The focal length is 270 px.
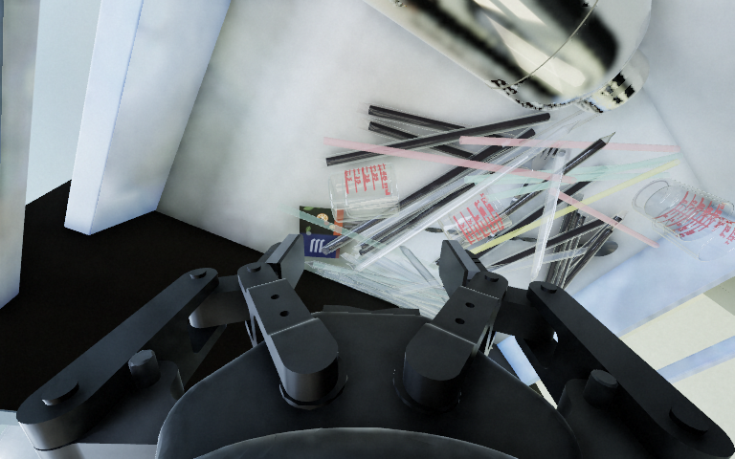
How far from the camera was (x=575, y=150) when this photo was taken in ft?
0.805

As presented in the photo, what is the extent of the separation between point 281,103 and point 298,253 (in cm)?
12.0

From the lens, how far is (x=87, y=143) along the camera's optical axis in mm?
153

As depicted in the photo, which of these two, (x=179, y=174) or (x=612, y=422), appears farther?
(x=179, y=174)

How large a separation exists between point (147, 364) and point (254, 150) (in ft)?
0.590

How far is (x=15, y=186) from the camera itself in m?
0.108

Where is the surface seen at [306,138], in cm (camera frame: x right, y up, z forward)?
(-4.7, 7.1, 21.2)

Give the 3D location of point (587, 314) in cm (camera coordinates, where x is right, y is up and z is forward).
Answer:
(6.9, -2.7, 8.5)

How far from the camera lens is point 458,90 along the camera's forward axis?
204 millimetres

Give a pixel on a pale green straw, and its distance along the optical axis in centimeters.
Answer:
(353, 235), 25.0 centimeters

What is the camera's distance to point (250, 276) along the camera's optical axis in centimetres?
10.0

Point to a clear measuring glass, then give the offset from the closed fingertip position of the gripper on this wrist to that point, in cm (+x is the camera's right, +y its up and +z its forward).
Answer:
(370, 190), offset (0.0, 4.1, 4.8)

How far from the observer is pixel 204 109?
0.192m

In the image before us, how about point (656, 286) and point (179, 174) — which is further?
point (656, 286)

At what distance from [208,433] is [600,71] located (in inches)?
8.23

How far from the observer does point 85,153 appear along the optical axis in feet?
0.511

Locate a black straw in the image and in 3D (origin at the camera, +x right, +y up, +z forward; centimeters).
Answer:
(590, 226), at (23.1, 0.3, 28.2)

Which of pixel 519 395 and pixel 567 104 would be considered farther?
pixel 567 104

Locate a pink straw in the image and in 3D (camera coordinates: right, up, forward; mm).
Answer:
(333, 143), at (-25, 64, 202)

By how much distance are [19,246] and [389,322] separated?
0.178m

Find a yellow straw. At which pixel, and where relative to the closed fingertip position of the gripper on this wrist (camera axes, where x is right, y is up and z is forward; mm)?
(647,174), offset (259, 63, 101)

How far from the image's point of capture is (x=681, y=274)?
1.019 ft
